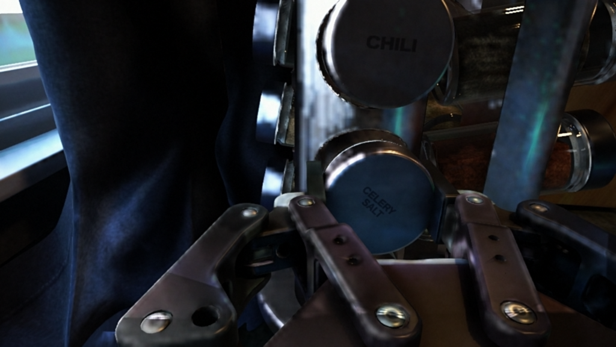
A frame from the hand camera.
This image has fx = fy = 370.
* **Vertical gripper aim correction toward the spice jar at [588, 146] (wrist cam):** Up
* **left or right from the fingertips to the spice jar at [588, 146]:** Right
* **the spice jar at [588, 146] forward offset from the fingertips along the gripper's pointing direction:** 1.2cm
